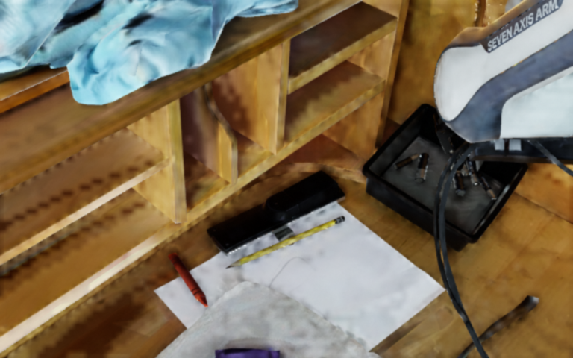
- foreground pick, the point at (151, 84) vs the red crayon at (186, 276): point at (151, 84)
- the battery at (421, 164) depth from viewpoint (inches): 36
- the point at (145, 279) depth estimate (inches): 31
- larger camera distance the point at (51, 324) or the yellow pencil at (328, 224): yellow pencil at (328, 224)
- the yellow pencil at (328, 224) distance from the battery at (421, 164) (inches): 6
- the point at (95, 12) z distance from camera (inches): 15
